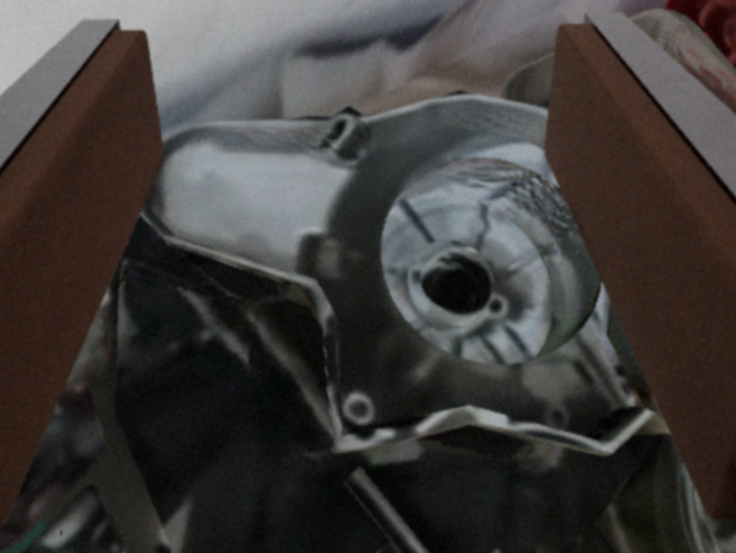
Pixel x=67, y=391 is it farther from camera than pixel x=510, y=411? Reply YES or NO.
YES
Please identify which of pixel x=23, y=220 and pixel x=559, y=550 is nearest the camera.
Pixel x=23, y=220.
Estimate how far from the lens pixel x=553, y=182 is.
The depth is 32.2 cm.
Is it the case that pixel x=422, y=413 lies farther from the camera than pixel x=587, y=219? Reply YES or NO.
YES
What's the distance between pixel x=422, y=413 and pixel x=553, y=182?
About 10.9 cm.
How far is pixel x=67, y=391 from pixel x=23, y=220?
My estimate is 34.2 cm.
